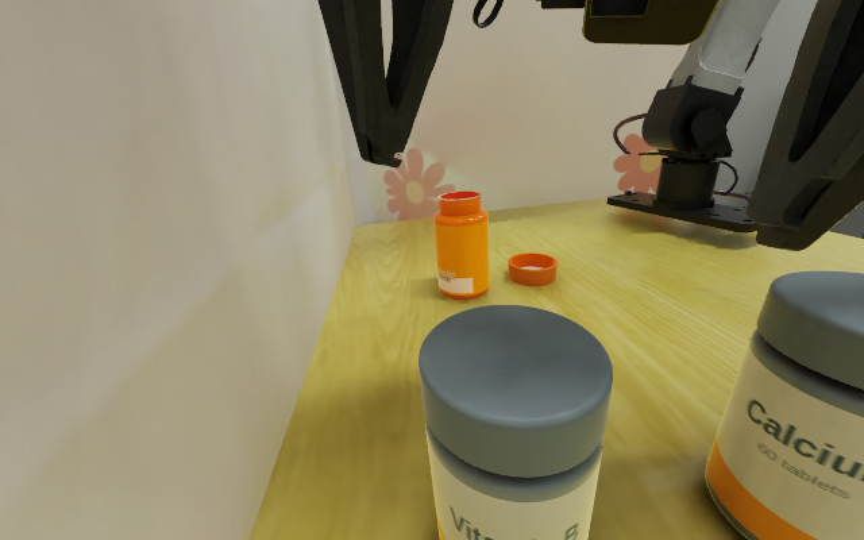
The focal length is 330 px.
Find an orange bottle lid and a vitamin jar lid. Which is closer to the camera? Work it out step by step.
Orange bottle lid: at (525, 272), depth ≈ 32.8 cm
Vitamin jar lid: at (554, 369), depth ≈ 8.0 cm
Compare the depths: 8.0 < 32.8
Closer: vitamin jar lid
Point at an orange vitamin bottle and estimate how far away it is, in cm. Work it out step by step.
Pixel: (458, 239)
Opposite edges: (460, 191), (462, 299)
Size in the image = √((462 − 460)² + (299 − 191)²) = 108 px
Physical size ≈ 10.4 cm
Depth = focal length × physical size / size in the image = 330 × 10.4 / 108 = 31.8 cm
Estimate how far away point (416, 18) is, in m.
0.089
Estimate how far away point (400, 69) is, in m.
0.089
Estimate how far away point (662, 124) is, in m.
0.402
